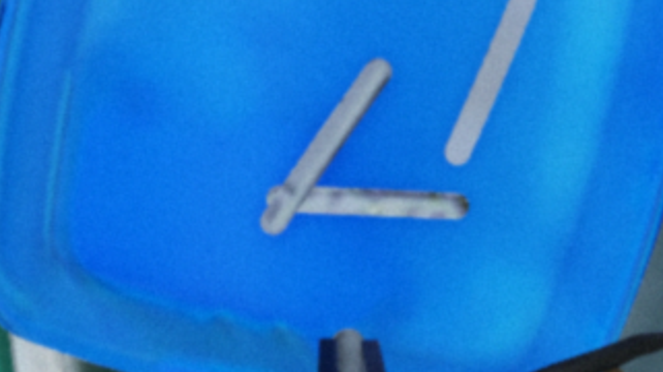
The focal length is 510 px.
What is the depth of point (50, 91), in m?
0.222
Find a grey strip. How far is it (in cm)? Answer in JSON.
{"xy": [381, 203], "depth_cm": 24.7}
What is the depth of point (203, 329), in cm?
24.9
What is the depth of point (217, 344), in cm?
24.4
